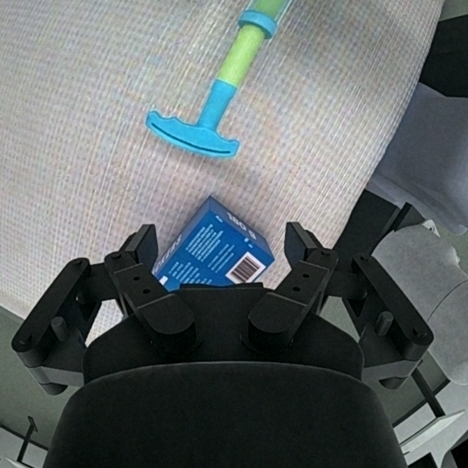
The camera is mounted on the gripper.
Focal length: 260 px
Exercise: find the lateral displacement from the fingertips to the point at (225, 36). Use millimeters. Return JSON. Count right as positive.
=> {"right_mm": 7}
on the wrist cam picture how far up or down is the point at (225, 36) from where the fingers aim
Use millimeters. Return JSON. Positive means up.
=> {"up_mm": 174}
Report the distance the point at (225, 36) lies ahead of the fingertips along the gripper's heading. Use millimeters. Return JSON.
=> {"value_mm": 160}
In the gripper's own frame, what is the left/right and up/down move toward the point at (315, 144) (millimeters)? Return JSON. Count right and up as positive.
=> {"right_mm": 116, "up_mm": 47}
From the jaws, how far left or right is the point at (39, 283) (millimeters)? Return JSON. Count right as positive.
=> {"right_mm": -311}
